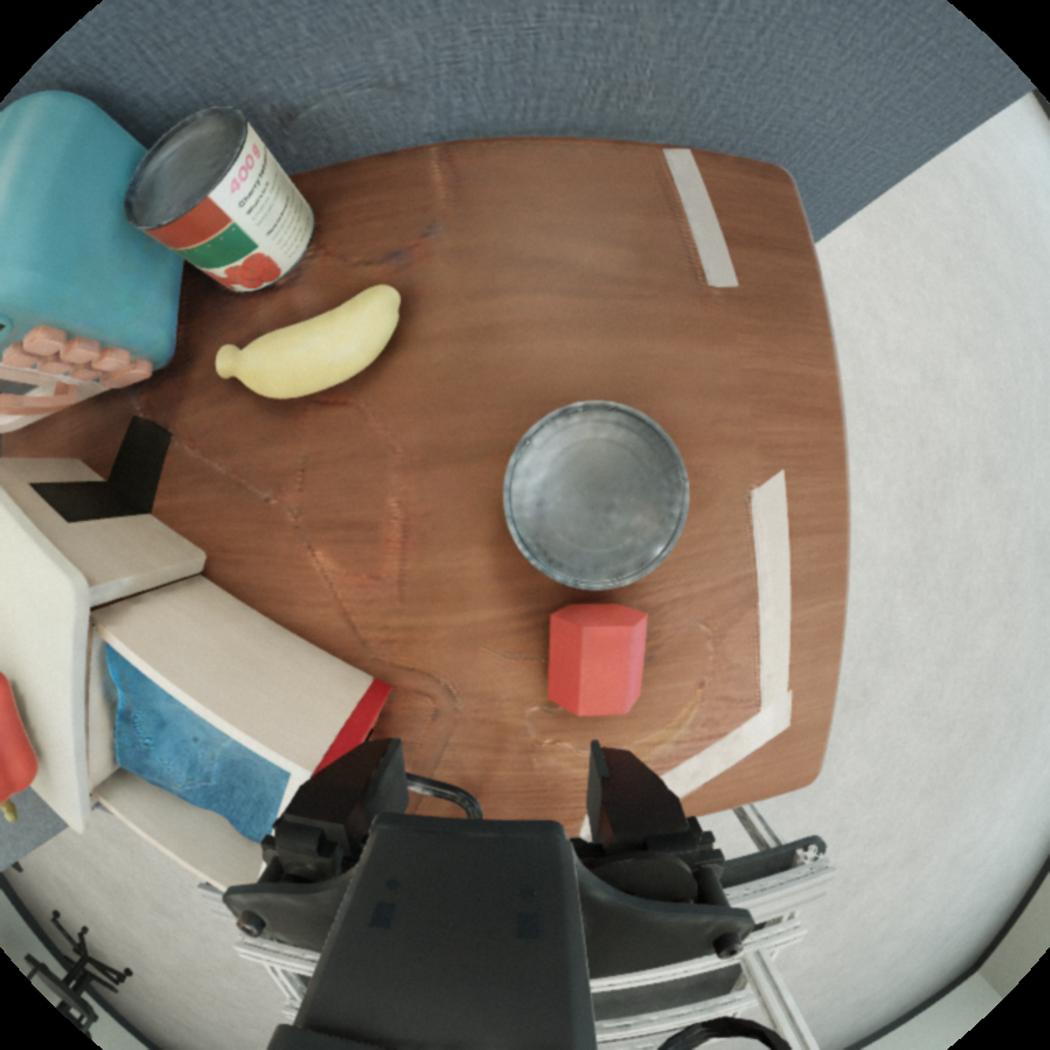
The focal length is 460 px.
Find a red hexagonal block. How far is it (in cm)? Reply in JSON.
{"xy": [602, 680], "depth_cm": 17.9}
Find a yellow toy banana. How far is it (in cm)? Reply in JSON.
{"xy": [331, 350], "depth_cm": 17.3}
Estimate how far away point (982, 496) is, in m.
0.913
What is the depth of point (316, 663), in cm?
19.6
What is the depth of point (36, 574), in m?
0.103
